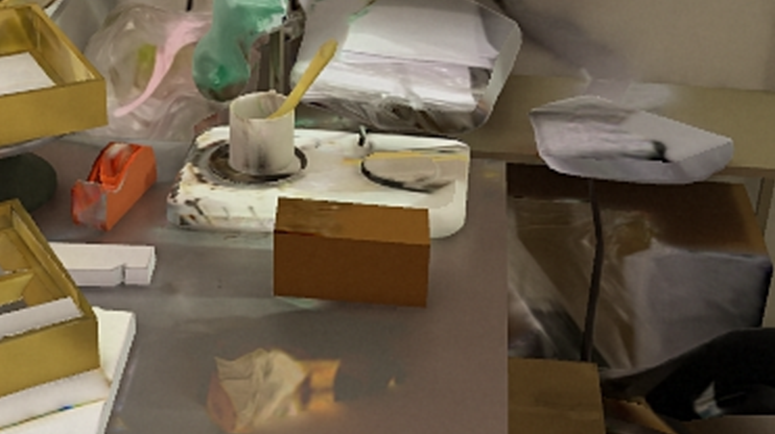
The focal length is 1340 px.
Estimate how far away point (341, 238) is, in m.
1.419
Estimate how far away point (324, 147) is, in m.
1.710
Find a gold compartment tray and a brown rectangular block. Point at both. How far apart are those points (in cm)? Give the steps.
Gold compartment tray: at (42, 309), depth ≈ 125.3 cm
Brown rectangular block: at (347, 249), depth ≈ 142.5 cm
Gap in the image plane ≈ 28.8 cm
Depth gap = 142.5 - 125.3 = 17.2 cm
Total distance = sqrt(gap in the image plane^2 + depth gap^2) = sqrt(28.8^2 + 17.2^2) = 33.5 cm
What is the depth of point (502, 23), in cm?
234.0
